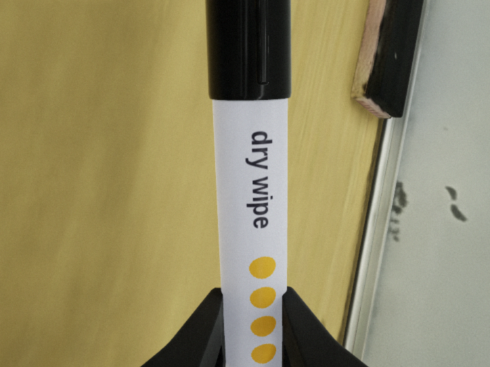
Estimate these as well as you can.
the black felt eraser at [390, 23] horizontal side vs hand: Right.
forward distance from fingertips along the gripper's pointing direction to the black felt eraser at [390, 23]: 198 mm.
